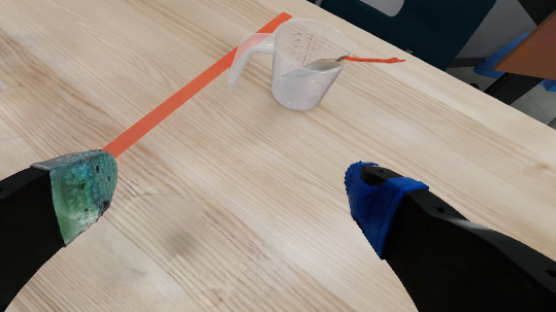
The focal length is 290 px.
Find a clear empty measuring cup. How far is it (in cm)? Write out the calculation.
Position in the image: (299, 89)
Edges: (279, 103), (306, 18)
Size in the image = √((306 − 279)² + (103 − 18)²) = 89 px
Actual size ≈ 11.2 cm
Distance = focal length × actual size ÷ size in the image = 290 × 11.2 ÷ 89 = 36.5 cm
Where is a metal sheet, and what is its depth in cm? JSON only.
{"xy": [328, 64], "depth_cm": 30.1}
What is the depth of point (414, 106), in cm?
42.3
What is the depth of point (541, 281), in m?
0.052
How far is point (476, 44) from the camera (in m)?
1.590
